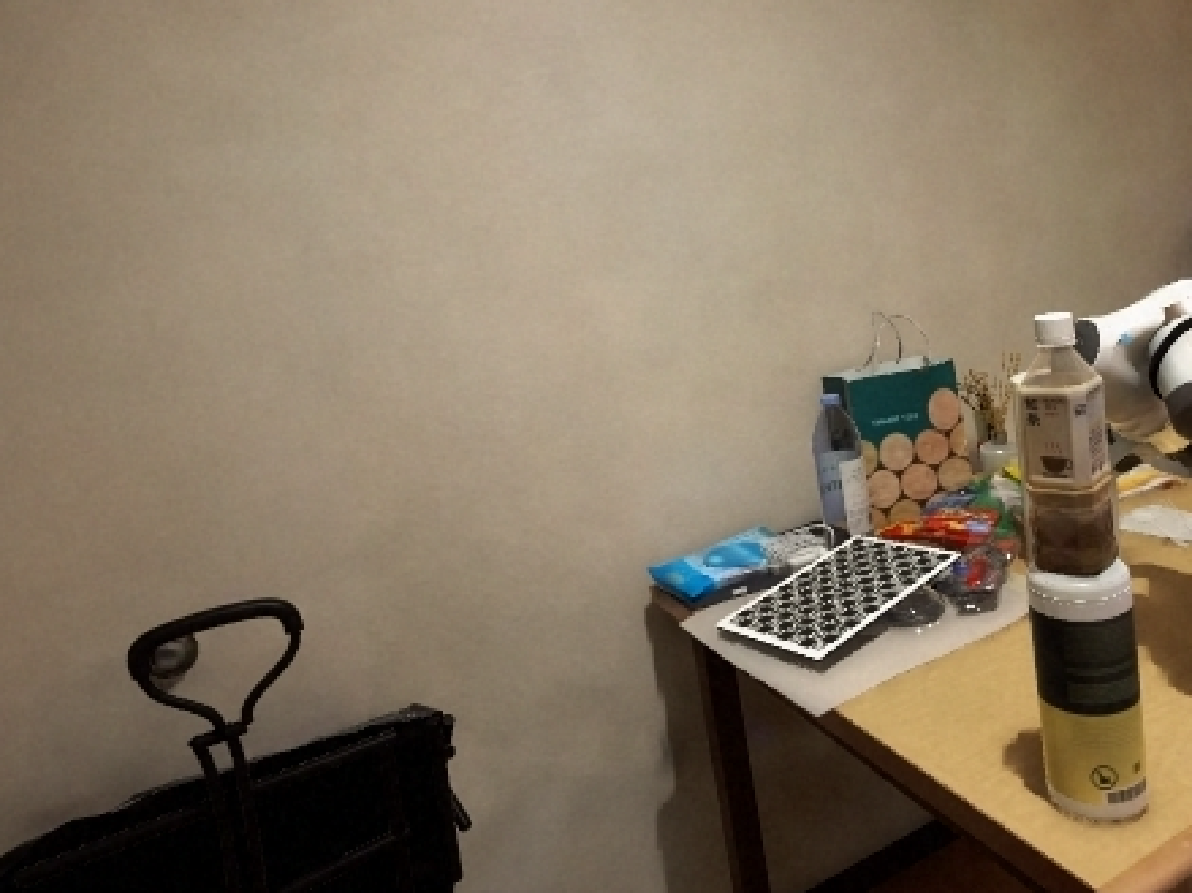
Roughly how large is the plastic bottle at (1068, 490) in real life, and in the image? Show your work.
Actual span ≈ 19.3 cm
Opposite edges: (1055, 345), (1077, 577)
Span in the image = sqrt((1077 - 1055)^2 + (577 - 345)^2) = 233 px
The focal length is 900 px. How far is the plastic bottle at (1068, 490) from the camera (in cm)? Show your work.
Depth = focal length * actual span / span in the image = 900 * 19.3 / 233 = 74.5 cm
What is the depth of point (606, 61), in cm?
139.7
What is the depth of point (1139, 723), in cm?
76.1
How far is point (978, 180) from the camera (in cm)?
177.1
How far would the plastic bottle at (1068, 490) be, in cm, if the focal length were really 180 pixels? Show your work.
Depth = focal length * actual span / span in the image = 180 * 19.3 / 233 = 14.9 cm
